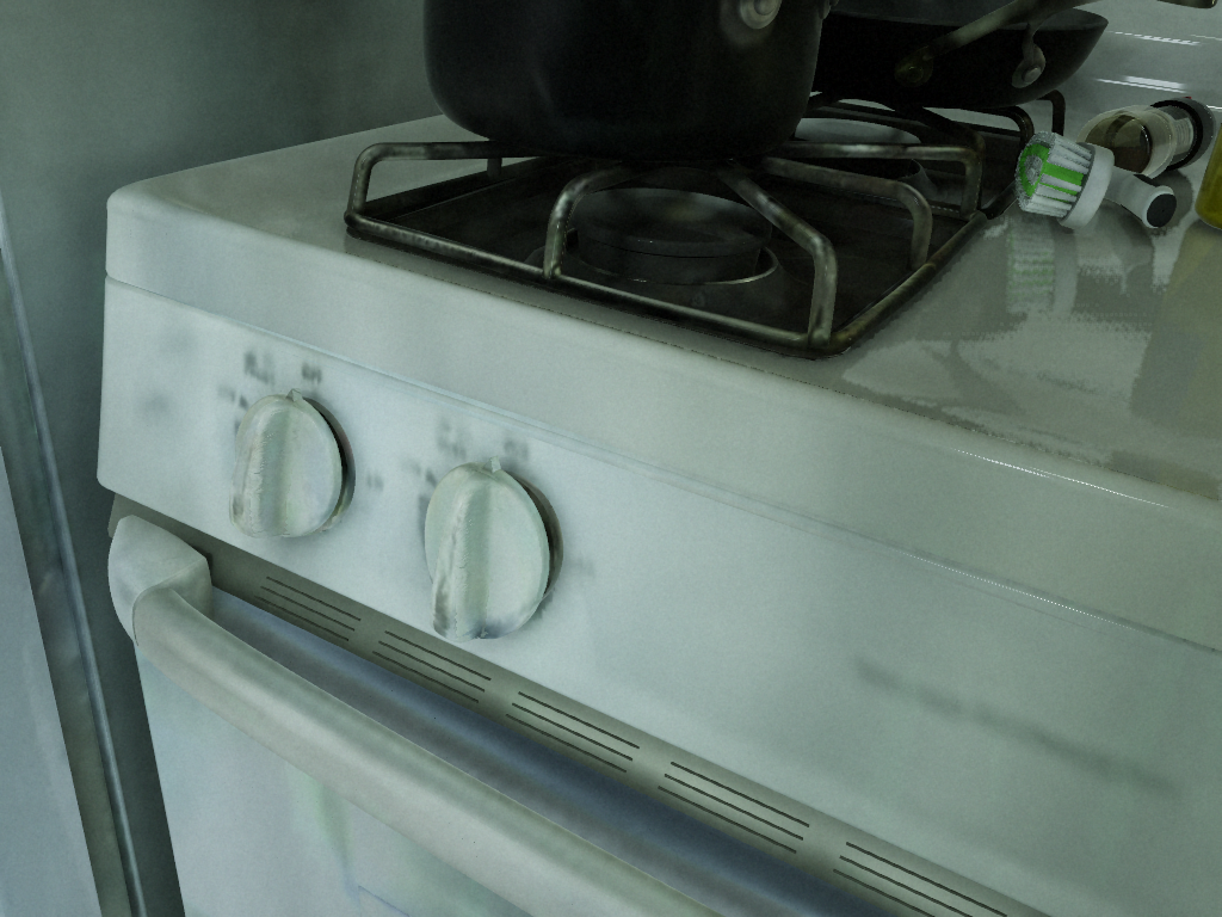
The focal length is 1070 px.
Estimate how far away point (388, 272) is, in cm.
36.6
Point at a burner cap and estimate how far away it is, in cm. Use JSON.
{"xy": [703, 235], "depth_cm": 44.0}
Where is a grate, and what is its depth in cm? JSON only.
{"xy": [778, 172], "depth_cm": 44.3}
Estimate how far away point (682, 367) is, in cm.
31.8
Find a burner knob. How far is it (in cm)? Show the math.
Position in the image: (495, 585)
Endpoints: (487, 461), (499, 637)
Span in pixels = sqrt((499 - 487)^2 + (637 - 461)^2) = 176 px
Real span: about 6.1 cm
Depth = focal length * real span / span in pixels = 1070 * 6.1 / 176 = 37.1 cm
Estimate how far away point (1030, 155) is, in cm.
54.7
